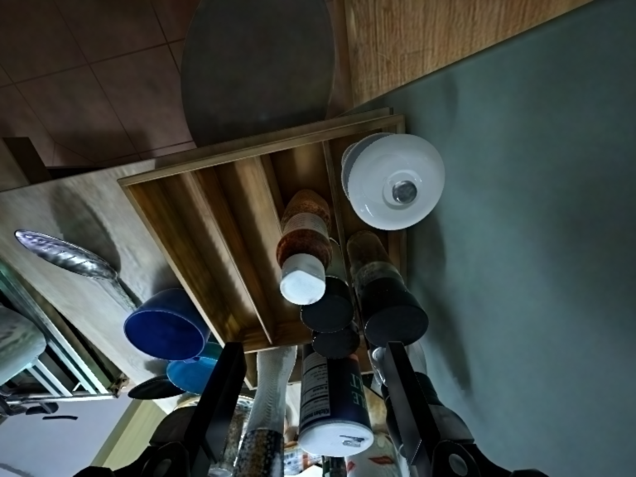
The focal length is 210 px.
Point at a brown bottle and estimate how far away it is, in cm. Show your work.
Location: (303, 211)
Edges: (280, 228), (330, 231)
Apparent size = √((330 − 280)² + (231 − 228)²) = 50 px
True size ≈ 4.7 cm
Depth = focal length × true size / apparent size = 210 × 4.7 / 50 = 19.7 cm
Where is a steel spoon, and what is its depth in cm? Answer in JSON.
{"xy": [104, 268], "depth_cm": 30.0}
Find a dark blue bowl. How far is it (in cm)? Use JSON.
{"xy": [165, 330], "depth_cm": 34.6}
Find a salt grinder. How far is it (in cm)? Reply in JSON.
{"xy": [274, 405], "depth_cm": 26.8}
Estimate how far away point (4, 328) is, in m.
0.34
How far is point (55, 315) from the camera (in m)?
0.39
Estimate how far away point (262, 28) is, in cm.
40.3
